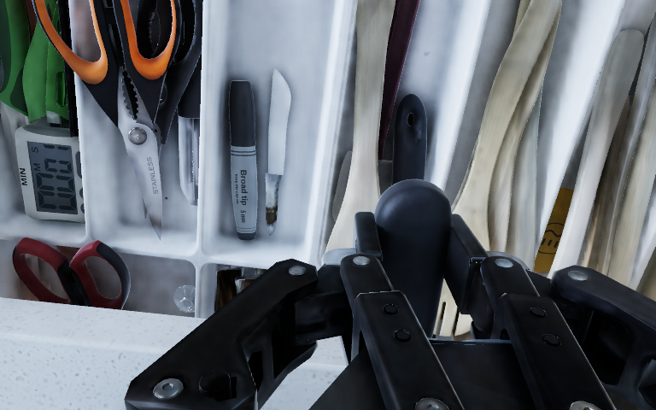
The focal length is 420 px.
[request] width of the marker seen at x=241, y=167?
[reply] 2.1 cm
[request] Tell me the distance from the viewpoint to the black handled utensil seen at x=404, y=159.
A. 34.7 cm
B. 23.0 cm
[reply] A.
